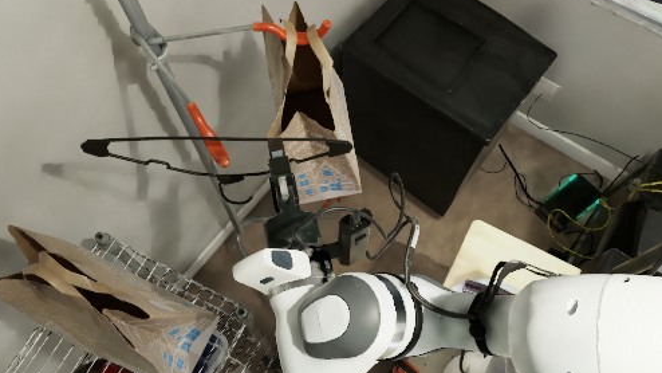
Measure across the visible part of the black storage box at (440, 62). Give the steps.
Physical size ≈ 81.1 cm
Edges: (368, 163), (483, 4)
Size in the image = √((483 − 368)² + (163 − 4)²) = 196 px
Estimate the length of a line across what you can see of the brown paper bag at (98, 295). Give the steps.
Physical size ≈ 17.2 cm
Edges: (74, 344), (114, 264)
Size in the image = √((114 − 74)² + (344 − 264)²) = 89 px
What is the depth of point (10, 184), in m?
1.043
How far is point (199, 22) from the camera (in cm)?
124.4
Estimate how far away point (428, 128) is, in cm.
180.2
